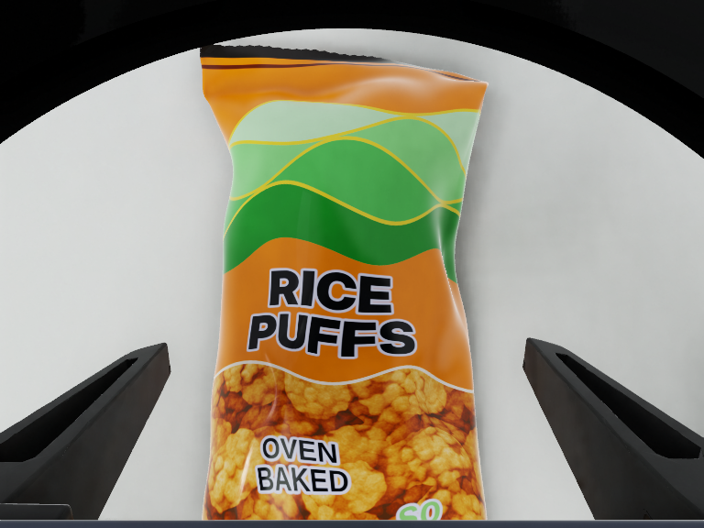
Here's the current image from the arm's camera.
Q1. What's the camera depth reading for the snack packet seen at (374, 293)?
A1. About 0.147m

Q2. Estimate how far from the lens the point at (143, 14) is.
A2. About 0.015m

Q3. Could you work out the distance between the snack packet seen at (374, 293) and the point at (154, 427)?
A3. About 0.100m

